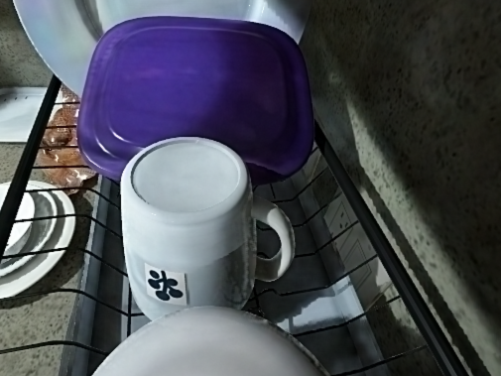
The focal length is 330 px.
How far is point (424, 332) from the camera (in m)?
0.174
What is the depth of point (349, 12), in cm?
35.0
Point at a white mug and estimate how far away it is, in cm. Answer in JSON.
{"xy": [182, 267], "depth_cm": 16.7}
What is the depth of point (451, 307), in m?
0.216
